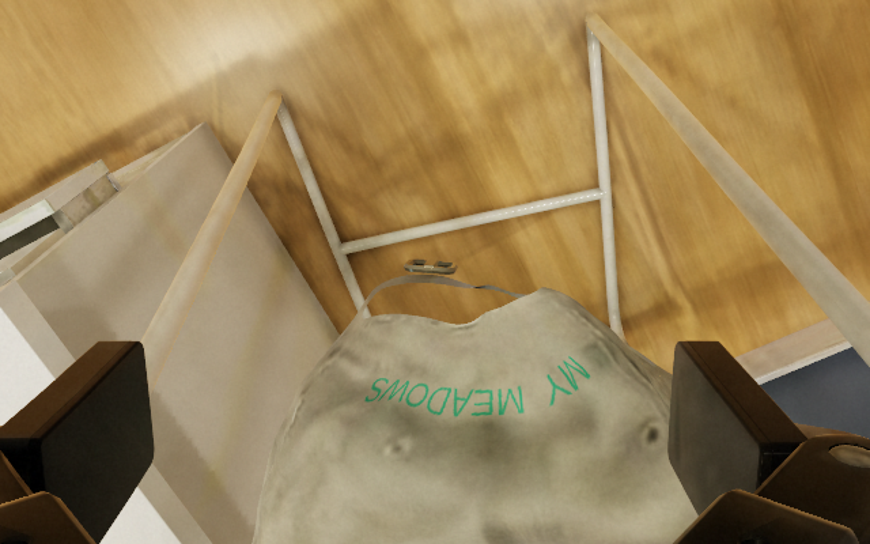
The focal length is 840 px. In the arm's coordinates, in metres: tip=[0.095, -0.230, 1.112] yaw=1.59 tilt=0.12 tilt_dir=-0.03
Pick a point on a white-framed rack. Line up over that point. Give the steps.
White-framed rack: at (779, 226)
Spot straight below the gripper: above the image
Offset right in the image: about 0.216 m
Offset up in the image: about -0.099 m
Image right, in the arm's axes = (cos(yaw), sin(yaw)) = (cos(1.59), sin(1.59)) = (-0.019, 1.000)
Image up, in the arm's axes = (-sin(yaw), cos(yaw)) = (-1.000, -0.019)
Move = offset right * image right + offset up * image up = 0.216 * (-0.019, 1.000) + (-0.099) * (-1.000, -0.019) = (0.095, 0.218) m
New position = tip + move = (0.095, -0.230) + (0.095, 0.218) = (0.190, -0.012) m
Length of the move = sqrt(0.095^2 + 0.218^2) = 0.238 m
Lined up to begin with (within 0.02 m)? 0.238 >= 0.02, so no
